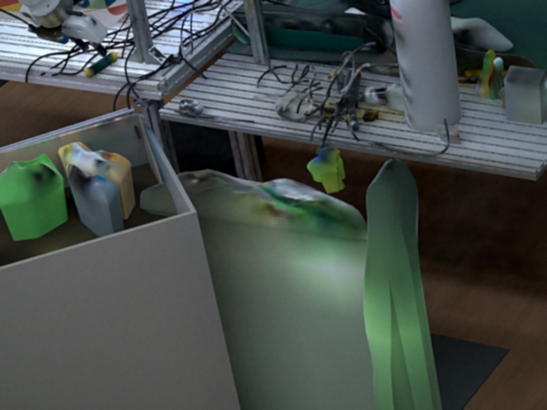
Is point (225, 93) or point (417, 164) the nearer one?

Point (225, 93)

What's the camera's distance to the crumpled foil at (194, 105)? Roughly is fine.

4.6 metres

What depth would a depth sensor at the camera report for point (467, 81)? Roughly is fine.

4.5 metres

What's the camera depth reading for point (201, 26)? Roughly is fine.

4.9 metres

